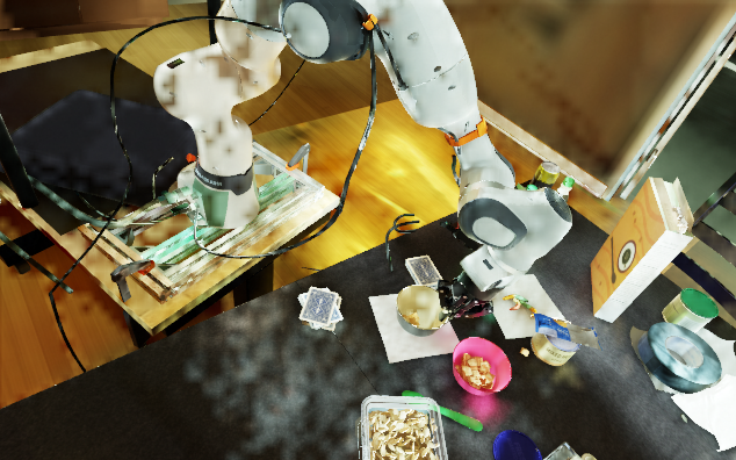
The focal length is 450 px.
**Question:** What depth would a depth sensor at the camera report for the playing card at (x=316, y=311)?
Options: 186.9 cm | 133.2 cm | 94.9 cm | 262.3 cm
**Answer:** 94.9 cm

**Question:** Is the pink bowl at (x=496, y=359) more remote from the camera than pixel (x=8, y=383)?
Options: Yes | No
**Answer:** No

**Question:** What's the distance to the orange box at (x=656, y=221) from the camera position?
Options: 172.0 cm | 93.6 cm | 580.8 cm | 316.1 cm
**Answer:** 93.6 cm

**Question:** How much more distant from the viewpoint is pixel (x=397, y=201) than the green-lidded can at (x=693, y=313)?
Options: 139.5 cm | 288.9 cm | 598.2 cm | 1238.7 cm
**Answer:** 139.5 cm

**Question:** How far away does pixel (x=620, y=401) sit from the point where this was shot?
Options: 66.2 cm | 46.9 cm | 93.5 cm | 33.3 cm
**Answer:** 93.5 cm

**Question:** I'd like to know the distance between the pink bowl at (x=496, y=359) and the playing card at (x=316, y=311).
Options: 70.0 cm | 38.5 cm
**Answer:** 38.5 cm

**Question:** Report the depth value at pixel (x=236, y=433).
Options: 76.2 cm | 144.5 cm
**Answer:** 76.2 cm

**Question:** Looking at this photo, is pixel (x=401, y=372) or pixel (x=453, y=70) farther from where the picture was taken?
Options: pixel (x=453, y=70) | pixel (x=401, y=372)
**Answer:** pixel (x=401, y=372)

